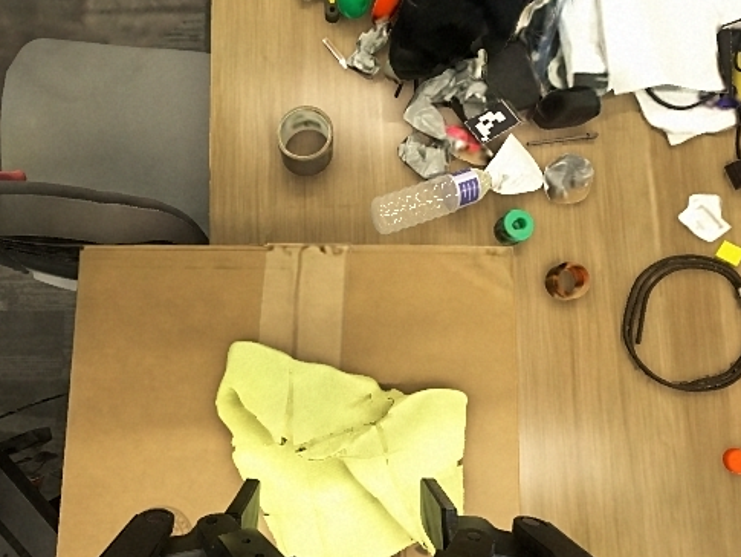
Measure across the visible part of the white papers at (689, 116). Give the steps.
Actual span ~ 8.8 cm
Opposite edges: (681, 85), (695, 135)
Span in the image = sqrt((695 - 681)**2 + (135 - 85)**2) = 52 px
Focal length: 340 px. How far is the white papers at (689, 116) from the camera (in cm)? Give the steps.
Depth = focal length * actual span / span in the image = 340 * 8.8 / 52 = 57.5 cm
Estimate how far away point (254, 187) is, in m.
0.55
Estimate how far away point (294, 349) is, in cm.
26.8
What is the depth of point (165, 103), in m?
0.72
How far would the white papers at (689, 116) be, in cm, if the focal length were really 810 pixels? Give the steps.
Depth = focal length * actual span / span in the image = 810 * 8.8 / 52 = 137.1 cm
